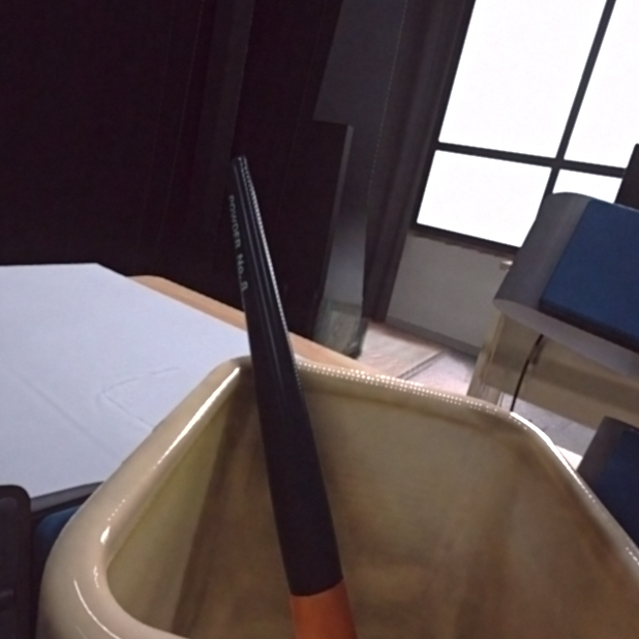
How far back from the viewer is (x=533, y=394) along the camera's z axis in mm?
1471

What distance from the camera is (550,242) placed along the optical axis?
0.08 m

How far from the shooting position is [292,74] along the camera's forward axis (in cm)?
139.4

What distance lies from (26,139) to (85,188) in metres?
0.19

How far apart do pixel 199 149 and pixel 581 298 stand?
1.56m

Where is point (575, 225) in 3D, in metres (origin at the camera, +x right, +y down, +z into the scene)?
(0.047, -0.017, 0.079)

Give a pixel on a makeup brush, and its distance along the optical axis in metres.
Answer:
(315, 572), 0.092 metres

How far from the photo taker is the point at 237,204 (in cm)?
10.9

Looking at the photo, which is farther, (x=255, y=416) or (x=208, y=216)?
(x=208, y=216)

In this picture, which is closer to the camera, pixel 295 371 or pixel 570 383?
pixel 295 371

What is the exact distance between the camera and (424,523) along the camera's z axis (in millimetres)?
122

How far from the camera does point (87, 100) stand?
3.744 feet

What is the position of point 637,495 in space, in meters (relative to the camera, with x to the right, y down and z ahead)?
(0.061, 0.034, 0.084)

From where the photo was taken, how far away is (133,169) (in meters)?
1.29

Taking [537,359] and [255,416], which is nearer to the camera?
[255,416]

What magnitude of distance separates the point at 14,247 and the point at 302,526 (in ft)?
4.37

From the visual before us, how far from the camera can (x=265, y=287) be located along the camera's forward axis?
105 millimetres

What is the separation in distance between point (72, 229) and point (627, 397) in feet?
5.61
